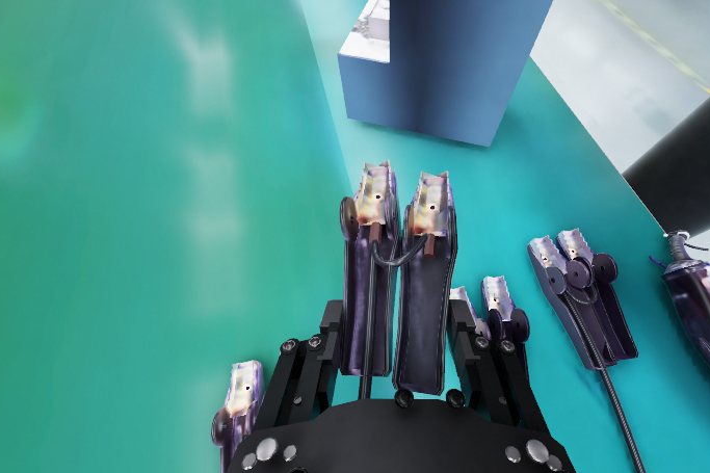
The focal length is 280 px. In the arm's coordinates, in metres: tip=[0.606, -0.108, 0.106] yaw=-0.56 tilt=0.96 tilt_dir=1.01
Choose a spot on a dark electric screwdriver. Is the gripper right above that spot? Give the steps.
Dark electric screwdriver: at (709, 296)
Spot straight below the gripper: (393, 339)
Error right in the picture ≈ 0.251 m
Error up in the picture ≈ 0.030 m
Picture right, in the arm's axes = (cos(yaw), sin(yaw)) = (cos(-0.56), sin(-0.56)) = (0.847, -0.531)
Picture up, in the arm's axes = (-sin(yaw), cos(yaw)) = (0.531, 0.847)
Move = error right × picture right + error up × picture up = 0.251 × (0.847, -0.531) + 0.030 × (0.531, 0.847) = (0.229, -0.108) m
Goal = tip + move = (0.606, -0.108) + (0.229, -0.108) = (0.835, -0.216) m
Length of the move = √(0.229² + (-0.108)²) = 0.253 m
Lined up (within 0.02 m)? 0.253 ≥ 0.02, so no
